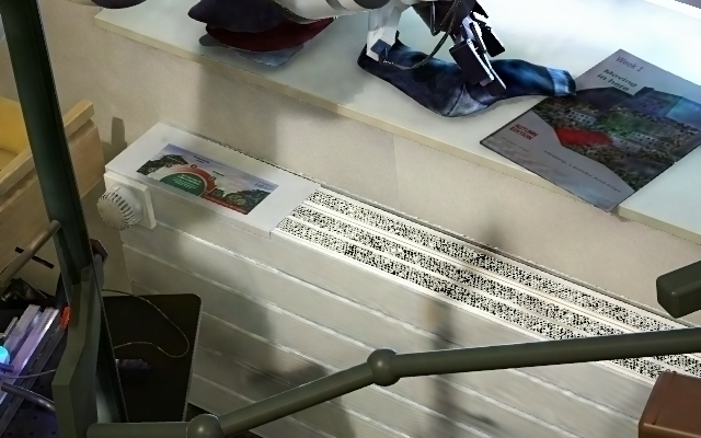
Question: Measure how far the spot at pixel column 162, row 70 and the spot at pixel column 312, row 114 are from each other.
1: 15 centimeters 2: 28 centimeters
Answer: 2

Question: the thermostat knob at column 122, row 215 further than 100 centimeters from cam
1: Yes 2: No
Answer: 1

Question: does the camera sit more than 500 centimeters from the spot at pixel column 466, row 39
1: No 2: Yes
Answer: 1

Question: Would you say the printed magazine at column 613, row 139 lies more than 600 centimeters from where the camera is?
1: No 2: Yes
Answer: 1

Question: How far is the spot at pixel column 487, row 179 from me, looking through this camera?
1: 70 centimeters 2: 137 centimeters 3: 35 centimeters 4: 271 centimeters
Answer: 4

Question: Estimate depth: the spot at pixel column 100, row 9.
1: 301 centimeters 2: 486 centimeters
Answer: 1

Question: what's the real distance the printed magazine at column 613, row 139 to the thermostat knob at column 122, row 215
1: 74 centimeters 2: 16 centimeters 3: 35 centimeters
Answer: 1

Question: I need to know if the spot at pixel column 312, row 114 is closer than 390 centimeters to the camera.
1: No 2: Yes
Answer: 2

